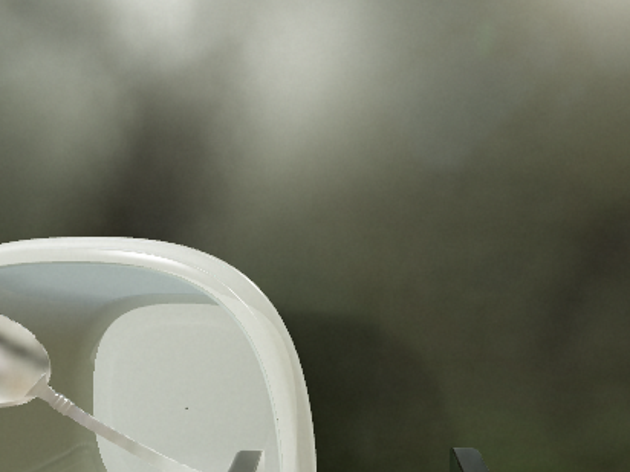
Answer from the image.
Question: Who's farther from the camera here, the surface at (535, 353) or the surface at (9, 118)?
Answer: surface at (9, 118)

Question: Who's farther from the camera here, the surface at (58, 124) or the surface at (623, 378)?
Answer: surface at (58, 124)

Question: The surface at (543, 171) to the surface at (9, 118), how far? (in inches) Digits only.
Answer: 10.1

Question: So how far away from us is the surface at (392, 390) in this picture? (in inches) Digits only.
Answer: 11.9

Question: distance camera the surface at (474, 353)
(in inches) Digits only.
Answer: 11.5

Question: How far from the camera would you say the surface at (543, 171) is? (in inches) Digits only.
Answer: 11.1

